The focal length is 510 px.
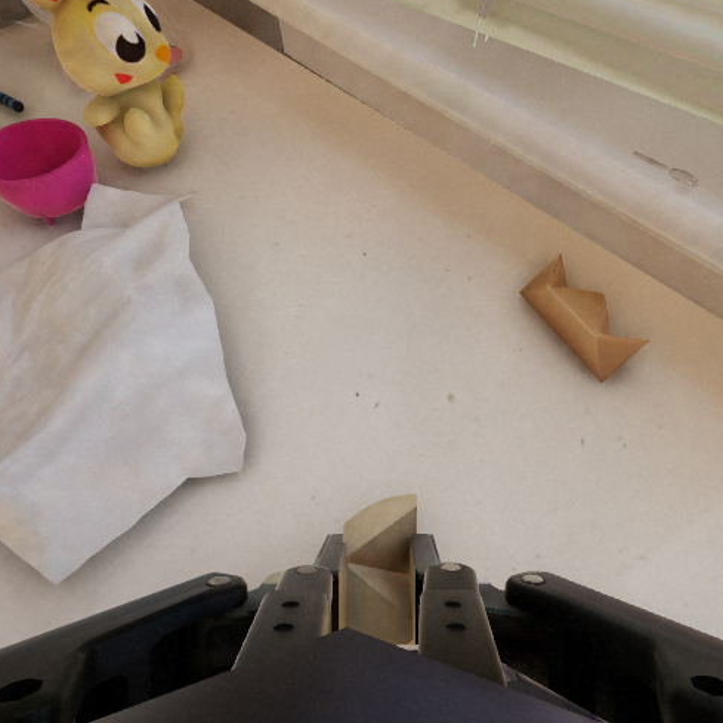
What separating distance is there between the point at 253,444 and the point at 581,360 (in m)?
0.16

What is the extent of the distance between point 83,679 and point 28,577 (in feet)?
0.48

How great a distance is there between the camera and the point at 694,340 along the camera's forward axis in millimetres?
250

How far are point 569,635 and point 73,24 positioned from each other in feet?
1.07

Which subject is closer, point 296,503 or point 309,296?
point 296,503

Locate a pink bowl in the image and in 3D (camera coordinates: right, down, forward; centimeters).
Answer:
(40, 161), at (-19.3, -12.1, 32.1)

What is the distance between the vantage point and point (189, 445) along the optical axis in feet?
0.71

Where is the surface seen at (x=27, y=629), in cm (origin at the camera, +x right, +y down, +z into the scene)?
(-11.9, 9.6, 19.2)

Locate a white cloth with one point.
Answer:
(117, 405)

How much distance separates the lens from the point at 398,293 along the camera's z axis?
0.895 ft

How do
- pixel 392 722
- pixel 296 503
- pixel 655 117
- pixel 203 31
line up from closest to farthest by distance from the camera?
pixel 392 722
pixel 296 503
pixel 655 117
pixel 203 31

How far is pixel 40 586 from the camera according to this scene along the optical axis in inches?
7.88

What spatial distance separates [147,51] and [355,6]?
0.12 meters

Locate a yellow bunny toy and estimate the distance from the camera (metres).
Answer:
[123, 42], 0.268 metres

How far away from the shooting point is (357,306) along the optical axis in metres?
0.27

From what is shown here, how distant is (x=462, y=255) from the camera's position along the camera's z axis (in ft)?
0.94

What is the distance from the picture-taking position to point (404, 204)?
0.31 metres

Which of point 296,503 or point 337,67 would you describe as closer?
point 296,503

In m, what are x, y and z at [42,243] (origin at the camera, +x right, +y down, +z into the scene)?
(-0.180, -0.067, 0.301)

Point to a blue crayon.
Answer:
(0, 96)

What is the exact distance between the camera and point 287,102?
14.74 inches
